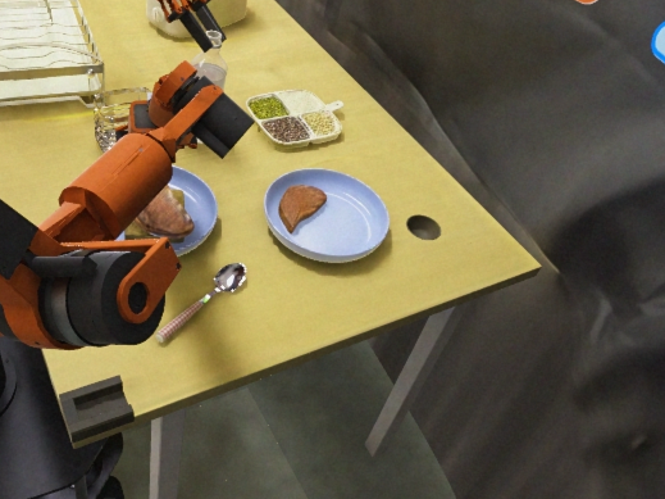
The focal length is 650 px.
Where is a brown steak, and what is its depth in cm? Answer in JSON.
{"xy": [300, 195], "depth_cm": 109.9}
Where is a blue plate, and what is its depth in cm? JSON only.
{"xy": [358, 219], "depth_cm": 110.6}
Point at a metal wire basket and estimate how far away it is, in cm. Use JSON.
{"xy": [104, 145], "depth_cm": 109.0}
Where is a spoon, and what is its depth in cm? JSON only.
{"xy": [235, 273], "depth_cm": 97.2}
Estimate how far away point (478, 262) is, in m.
1.08
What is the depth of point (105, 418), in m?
0.77
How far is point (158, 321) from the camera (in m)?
0.42
